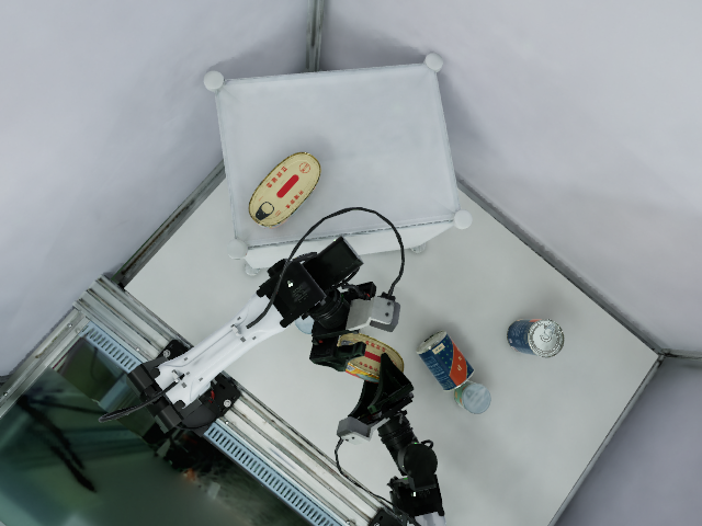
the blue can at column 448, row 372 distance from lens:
1029 mm
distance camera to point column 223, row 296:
1071 mm
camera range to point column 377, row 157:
835 mm
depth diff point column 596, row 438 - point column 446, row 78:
228 mm
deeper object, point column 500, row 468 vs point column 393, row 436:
point column 500, row 468
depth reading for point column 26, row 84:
523 mm
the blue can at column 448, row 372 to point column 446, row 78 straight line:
621 mm
